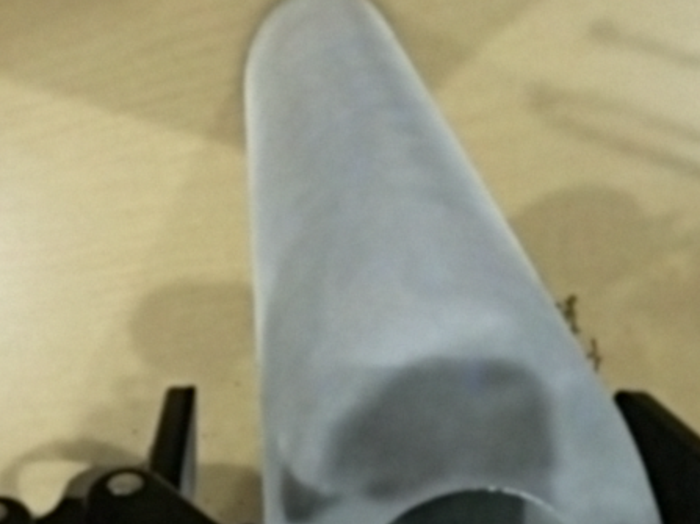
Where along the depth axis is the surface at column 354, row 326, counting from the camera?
Depth: 5.1 inches.
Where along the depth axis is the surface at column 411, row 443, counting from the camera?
Depth: 4.6 inches.
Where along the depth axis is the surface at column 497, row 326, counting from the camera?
Depth: 4.9 inches.
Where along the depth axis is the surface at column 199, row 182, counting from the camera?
Depth: 15.4 inches.
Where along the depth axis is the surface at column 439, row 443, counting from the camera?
Depth: 4.6 inches.
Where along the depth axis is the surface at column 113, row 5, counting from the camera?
Depth: 13.3 inches.
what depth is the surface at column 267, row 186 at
Its depth is about 8.2 inches.
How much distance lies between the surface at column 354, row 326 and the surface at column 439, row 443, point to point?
They're about 0.9 inches apart.
